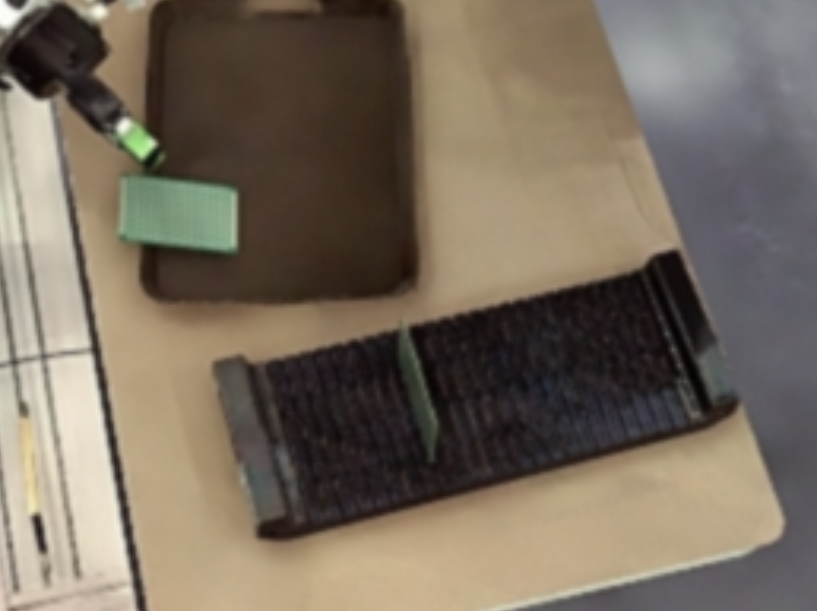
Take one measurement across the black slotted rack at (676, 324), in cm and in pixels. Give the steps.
Actual size ~ 48.1 cm
Edge pixels: (234, 455), (712, 330)
Size in the image = sqrt((712 - 234)**2 + (455 - 330)**2) = 494 px
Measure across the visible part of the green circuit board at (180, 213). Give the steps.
Actual size ~ 11.9 cm
Edge pixels: (120, 206), (237, 220)
Size in the image = sqrt((237 - 120)**2 + (220 - 206)**2) = 118 px
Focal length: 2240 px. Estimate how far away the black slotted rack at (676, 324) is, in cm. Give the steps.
Distance = focal length * actual size / size in the image = 2240 * 48.1 / 494 = 218.1 cm
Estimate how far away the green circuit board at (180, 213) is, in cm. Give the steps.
Distance = focal length * actual size / size in the image = 2240 * 11.9 / 118 = 225.9 cm
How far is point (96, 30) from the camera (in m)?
2.22
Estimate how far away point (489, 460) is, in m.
2.14
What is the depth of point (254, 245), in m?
2.29
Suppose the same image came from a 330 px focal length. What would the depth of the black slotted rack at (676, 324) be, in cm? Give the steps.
Distance = focal length * actual size / size in the image = 330 * 48.1 / 494 = 32.1 cm
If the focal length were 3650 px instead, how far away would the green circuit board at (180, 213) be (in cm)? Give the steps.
Distance = focal length * actual size / size in the image = 3650 * 11.9 / 118 = 368.1 cm
